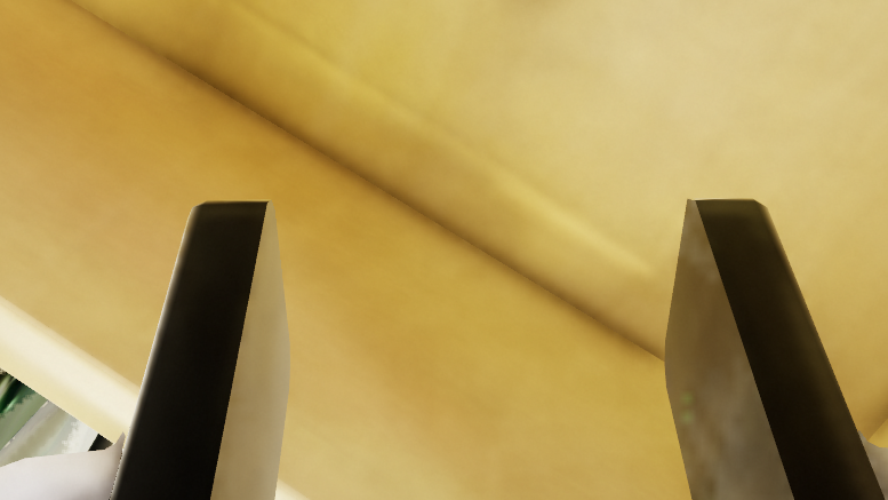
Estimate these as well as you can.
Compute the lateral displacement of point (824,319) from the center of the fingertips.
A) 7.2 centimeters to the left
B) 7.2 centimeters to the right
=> B) 7.2 centimeters to the right
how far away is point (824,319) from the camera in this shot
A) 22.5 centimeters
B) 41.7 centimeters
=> A) 22.5 centimeters
